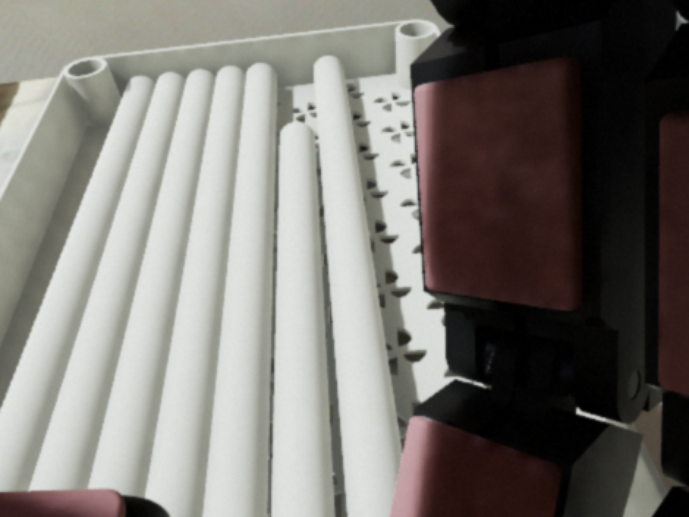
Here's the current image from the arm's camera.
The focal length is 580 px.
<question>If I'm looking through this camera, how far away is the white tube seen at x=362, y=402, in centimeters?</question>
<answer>~13.1 cm</answer>
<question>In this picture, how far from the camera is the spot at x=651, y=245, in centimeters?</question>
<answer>~6.0 cm</answer>
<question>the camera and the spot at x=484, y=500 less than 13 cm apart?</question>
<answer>yep</answer>
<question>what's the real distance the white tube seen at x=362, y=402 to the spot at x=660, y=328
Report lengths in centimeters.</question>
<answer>~8.2 cm</answer>
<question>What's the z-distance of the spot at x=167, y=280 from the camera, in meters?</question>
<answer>~0.166 m</answer>
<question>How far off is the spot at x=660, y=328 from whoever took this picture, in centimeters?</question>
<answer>~5.9 cm</answer>
